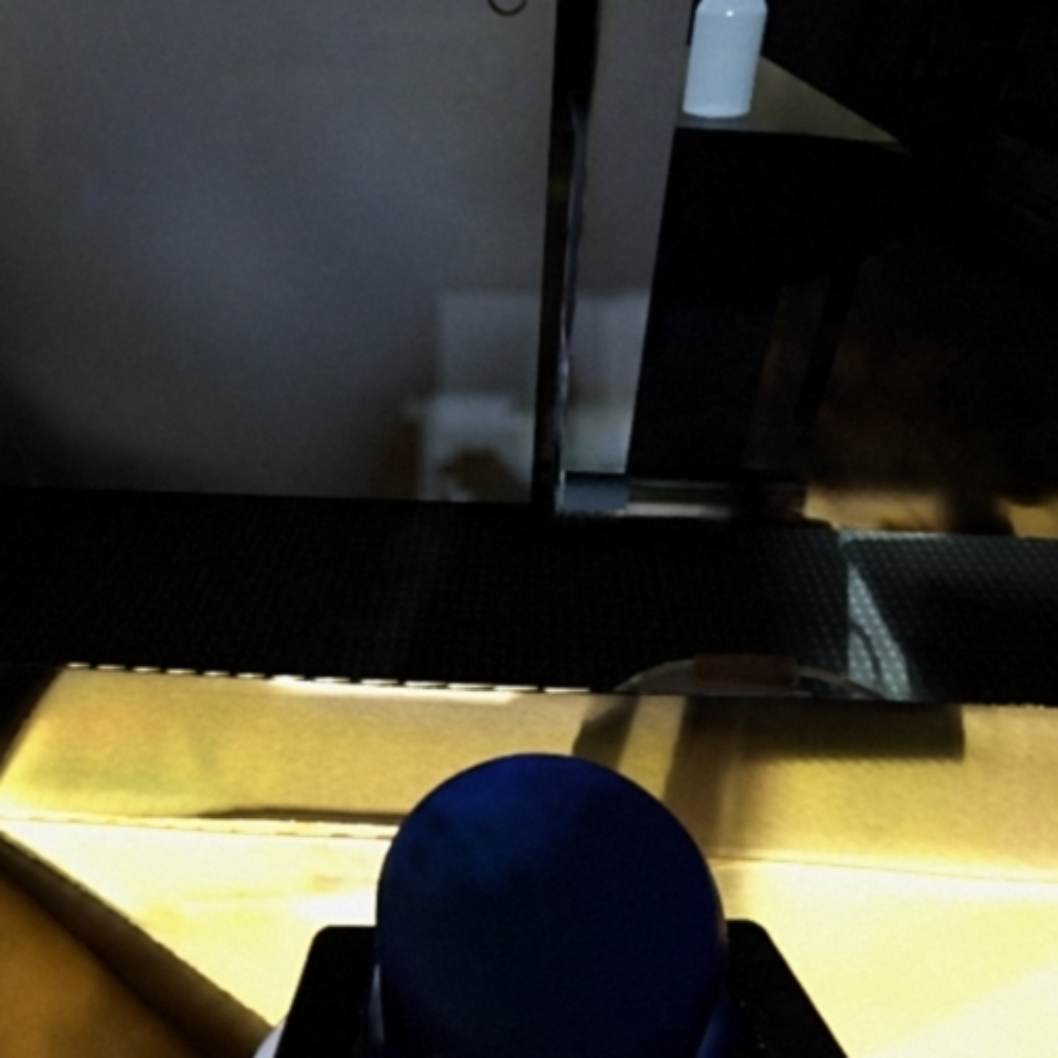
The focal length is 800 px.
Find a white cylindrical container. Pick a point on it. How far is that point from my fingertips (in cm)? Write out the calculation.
Where the fingertips would meet: pixel (539, 1018), depth ~ 7.7 cm
White cylindrical container: pixel (734, 76), depth ~ 143.9 cm
Ahead = object depth - fingertip depth = 143.9 - 7.7 = 136.2 cm
Right of the fingertips ~ 47.3 cm
Down from the fingertips ~ -88.8 cm
Distance = sqrt(ahead**2 + right**2 + down**2) = sqrt(136.2**2 + 47.3**2 + (-88.8)**2) = 169.3 cm
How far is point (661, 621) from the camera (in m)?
1.468
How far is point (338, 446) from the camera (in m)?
1.717
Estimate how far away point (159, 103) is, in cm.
132.9
